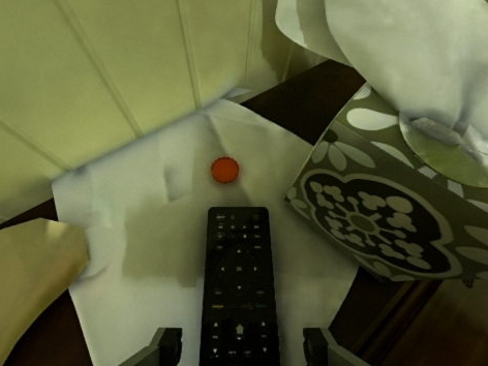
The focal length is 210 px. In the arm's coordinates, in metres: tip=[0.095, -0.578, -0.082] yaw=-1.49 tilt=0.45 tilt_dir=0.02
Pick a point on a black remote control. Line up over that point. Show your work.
Black remote control: at (239, 359)
Going straight down, the gripper lands at: (241, 333)
Offset right in the picture ≈ -0.001 m
Offset up in the picture ≈ -0.014 m
Picture right, in the arm's axes = (cos(yaw), sin(yaw)) = (cos(-1.49), sin(-1.49)) = (0.081, -0.997)
Picture up, in the arm's axes = (-sin(yaw), cos(yaw)) = (0.997, 0.081)
Move = offset right · picture right + offset up · picture up = -0.001 · (0.081, -0.997) + (-0.014) · (0.997, 0.081) = (-0.014, 0.000) m
New position = tip + move = (0.095, -0.578) + (-0.014, 0.000) = (0.081, -0.578) m
Distance to move = √((-0.014)² + 0.000²) = 0.014 m
Lined up before moving (within 0.02 m)? 0.014 < 0.02, so yes
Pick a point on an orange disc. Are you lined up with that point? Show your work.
Orange disc: at (221, 171)
Going straight down, the gripper lands at: (241, 333)
Offset right in the picture ≈ -0.019 m
Offset up in the picture ≈ 0.139 m
Picture right, in the arm's axes = (cos(yaw), sin(yaw)) = (cos(-1.49), sin(-1.49)) = (0.081, -0.997)
Picture up, in the arm's axes = (-sin(yaw), cos(yaw)) = (0.997, 0.081)
Move = offset right · picture right + offset up · picture up = -0.019 · (0.081, -0.997) + 0.139 · (0.997, 0.081) = (0.137, 0.030) m
New position = tip + move = (0.095, -0.578) + (0.137, 0.030) = (0.232, -0.548) m
Distance to move = √(0.137² + 0.030²) = 0.140 m
Lined up (within 0.02 m)? 0.140 ≥ 0.02, so no
